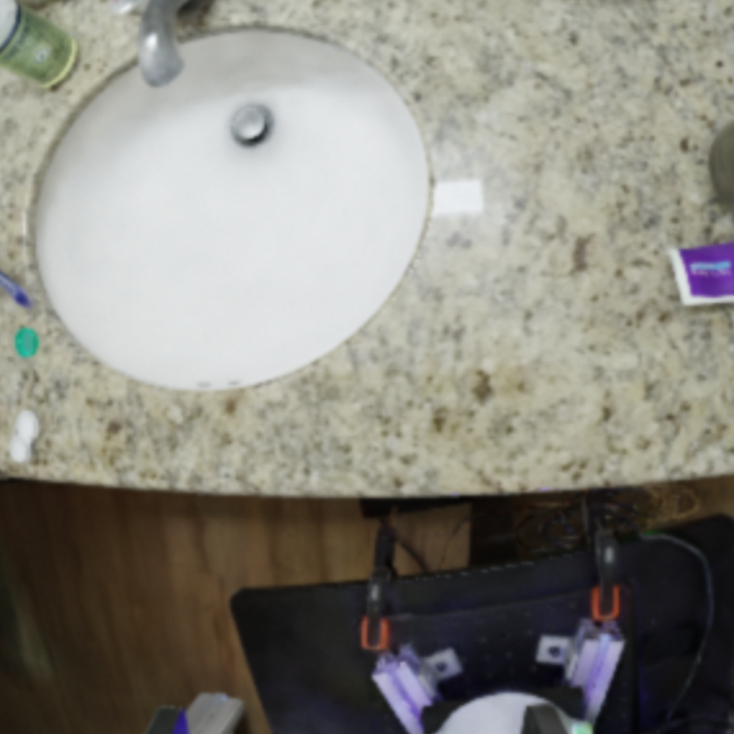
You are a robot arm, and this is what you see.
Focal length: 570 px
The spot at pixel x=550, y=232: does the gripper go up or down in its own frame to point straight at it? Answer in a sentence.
Move up.
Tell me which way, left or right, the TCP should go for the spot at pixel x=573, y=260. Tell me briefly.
Right, as far as I can tell.
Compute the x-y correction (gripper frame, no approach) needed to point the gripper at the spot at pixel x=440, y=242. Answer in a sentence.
You'd move 7.1cm right and 17.1cm up.
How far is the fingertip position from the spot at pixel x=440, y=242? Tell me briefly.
36.7cm.
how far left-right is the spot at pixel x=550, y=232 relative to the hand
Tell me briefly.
Roughly 15.8cm right for the spot at pixel x=550, y=232.
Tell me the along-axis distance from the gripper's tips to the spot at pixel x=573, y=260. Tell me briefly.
About 29.3cm along the axis.
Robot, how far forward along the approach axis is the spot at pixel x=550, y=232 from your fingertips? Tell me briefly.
Roughly 29.7cm.
